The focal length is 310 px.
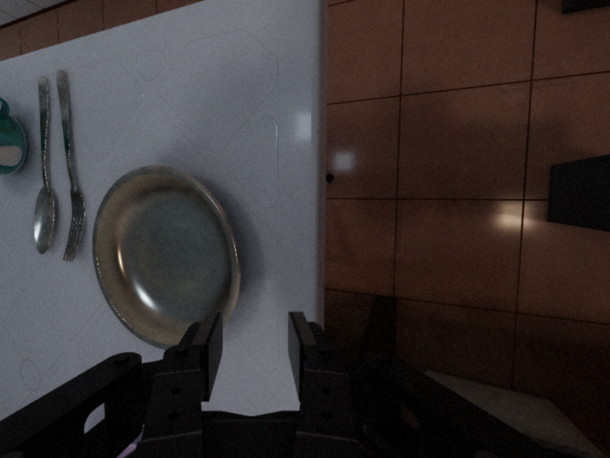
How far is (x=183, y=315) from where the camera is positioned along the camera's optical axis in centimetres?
29.2

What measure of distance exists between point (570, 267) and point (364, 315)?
52.2 centimetres

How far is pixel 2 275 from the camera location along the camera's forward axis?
37.4 centimetres

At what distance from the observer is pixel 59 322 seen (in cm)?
35.0

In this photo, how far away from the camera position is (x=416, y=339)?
0.99 m

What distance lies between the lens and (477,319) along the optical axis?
947 millimetres

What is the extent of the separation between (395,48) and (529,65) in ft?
1.07

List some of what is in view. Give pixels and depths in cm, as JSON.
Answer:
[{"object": "silver spoon", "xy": [47, 214], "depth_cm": 33.1}, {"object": "silver metal plate", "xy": [185, 262], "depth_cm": 28.4}, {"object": "silver fork", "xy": [76, 226], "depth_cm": 31.7}]

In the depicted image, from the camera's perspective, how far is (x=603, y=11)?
811 mm

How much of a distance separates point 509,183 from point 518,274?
0.24m

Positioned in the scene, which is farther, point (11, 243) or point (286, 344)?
point (11, 243)

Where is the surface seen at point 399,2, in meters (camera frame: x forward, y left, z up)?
(0.909, -0.258, 0.648)

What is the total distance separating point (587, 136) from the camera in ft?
2.77

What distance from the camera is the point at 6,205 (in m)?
0.35

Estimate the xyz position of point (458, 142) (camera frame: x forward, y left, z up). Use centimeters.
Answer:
(91.2, -40.6, 23.8)

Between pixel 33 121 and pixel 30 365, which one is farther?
pixel 30 365

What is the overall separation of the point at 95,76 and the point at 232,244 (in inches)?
9.69

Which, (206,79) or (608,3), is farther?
(608,3)
